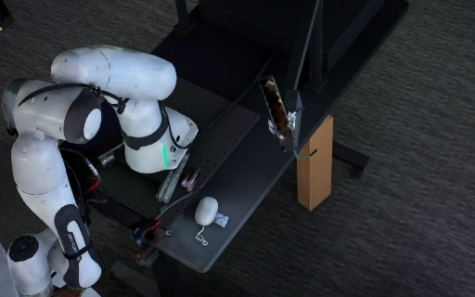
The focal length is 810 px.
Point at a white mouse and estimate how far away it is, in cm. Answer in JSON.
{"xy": [210, 208], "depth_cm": 216.3}
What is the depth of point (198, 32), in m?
2.612
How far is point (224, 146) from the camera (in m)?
2.307
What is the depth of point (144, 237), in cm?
216.1
